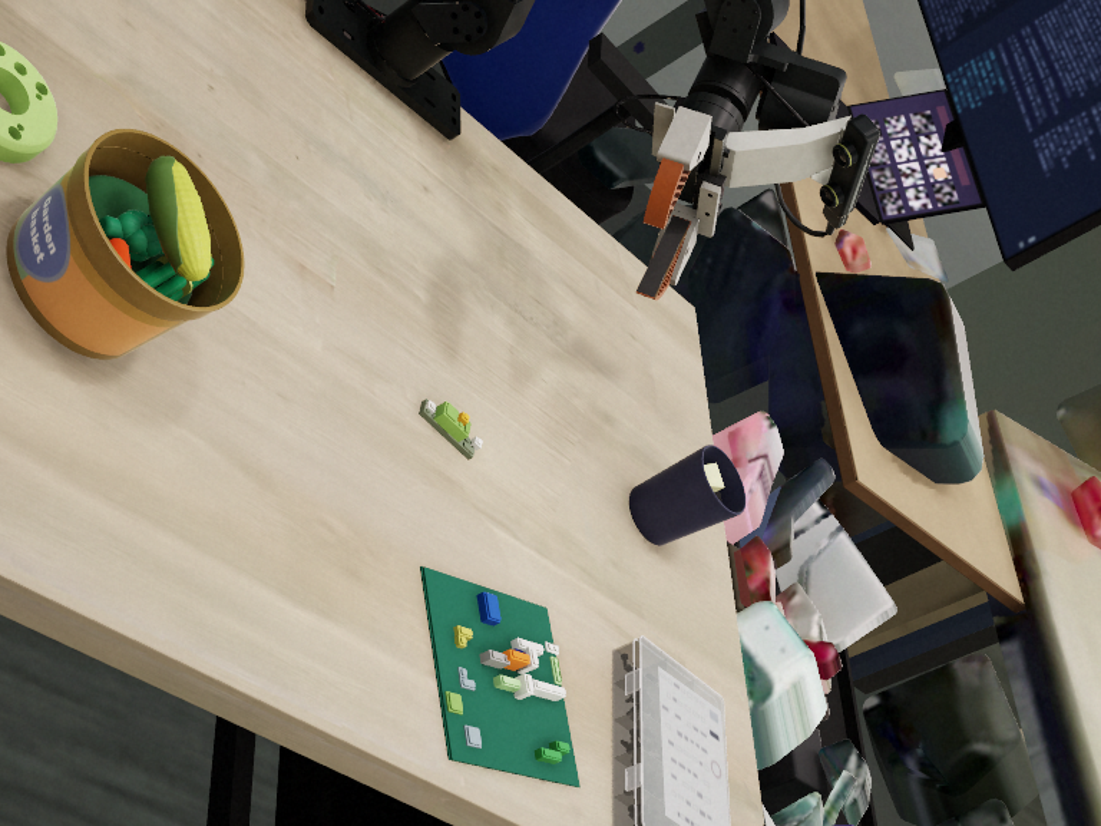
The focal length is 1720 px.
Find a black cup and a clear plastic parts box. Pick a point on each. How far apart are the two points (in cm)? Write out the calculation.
Black cup: pixel (654, 506), depth ~ 163.6 cm
Clear plastic parts box: pixel (690, 744), depth ~ 149.1 cm
Offset in the image plane ~ 20.0 cm
Depth offset = 163.6 - 149.1 = 14.5 cm
Total distance = sqrt(offset in the image plane**2 + depth offset**2) = sqrt(20.0**2 + 14.5**2) = 24.7 cm
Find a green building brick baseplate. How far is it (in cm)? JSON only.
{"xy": [509, 653], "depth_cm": 135.8}
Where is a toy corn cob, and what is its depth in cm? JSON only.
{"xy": [172, 230], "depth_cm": 110.4}
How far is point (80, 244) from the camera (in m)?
1.081
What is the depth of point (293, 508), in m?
1.253
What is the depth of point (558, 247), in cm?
177.8
